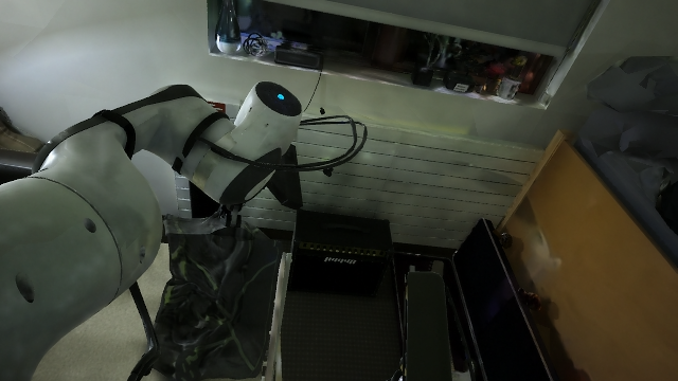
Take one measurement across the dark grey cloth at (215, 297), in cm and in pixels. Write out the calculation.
Physical size ≈ 20.6 cm
Opposite edges: (162, 293), (273, 303)
Size in the image = √((273 − 162)² + (303 − 293)²) = 111 px
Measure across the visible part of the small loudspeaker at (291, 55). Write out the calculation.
Physical size ≈ 20.7 cm
Opposite edges: (274, 53), (324, 61)
Size in the image = √((324 − 274)² + (61 − 53)²) = 51 px
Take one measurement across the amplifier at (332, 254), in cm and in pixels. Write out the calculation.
Physical size ≈ 48.9 cm
Opposite edges: (290, 249), (389, 261)
Size in the image = √((389 − 290)² + (261 − 249)²) = 100 px
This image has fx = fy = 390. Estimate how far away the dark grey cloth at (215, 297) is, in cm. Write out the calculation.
Distance = focal length × physical size ÷ size in the image = 390 × 20.6 ÷ 111 = 72.4 cm
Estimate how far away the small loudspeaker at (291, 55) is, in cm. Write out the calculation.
Distance = focal length × physical size ÷ size in the image = 390 × 20.7 ÷ 51 = 158.3 cm
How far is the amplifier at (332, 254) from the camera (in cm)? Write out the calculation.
Distance = focal length × physical size ÷ size in the image = 390 × 48.9 ÷ 100 = 190.7 cm
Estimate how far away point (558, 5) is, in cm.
152.3
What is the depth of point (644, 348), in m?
1.293
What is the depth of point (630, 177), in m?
1.511
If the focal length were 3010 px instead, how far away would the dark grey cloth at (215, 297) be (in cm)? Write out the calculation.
Distance = focal length × physical size ÷ size in the image = 3010 × 20.6 ÷ 111 = 558.6 cm
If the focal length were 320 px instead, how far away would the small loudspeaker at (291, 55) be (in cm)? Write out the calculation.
Distance = focal length × physical size ÷ size in the image = 320 × 20.7 ÷ 51 = 129.9 cm
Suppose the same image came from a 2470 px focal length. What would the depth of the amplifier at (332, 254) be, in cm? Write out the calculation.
Distance = focal length × physical size ÷ size in the image = 2470 × 48.9 ÷ 100 = 1207.8 cm
